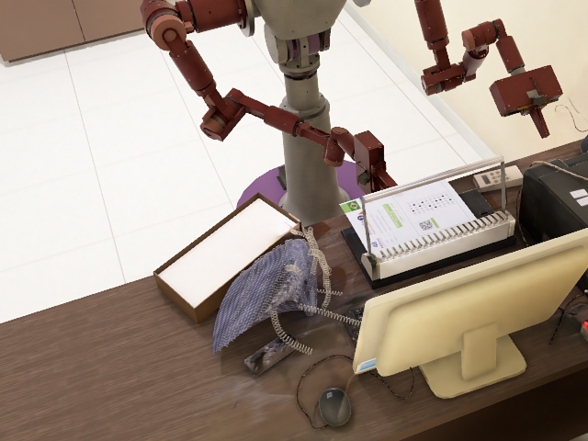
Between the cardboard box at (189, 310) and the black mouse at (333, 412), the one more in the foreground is the black mouse.
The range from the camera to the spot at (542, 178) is 5.3 ft.
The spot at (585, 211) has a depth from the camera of 5.1 ft.
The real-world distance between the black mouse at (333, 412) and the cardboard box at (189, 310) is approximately 1.3 ft.
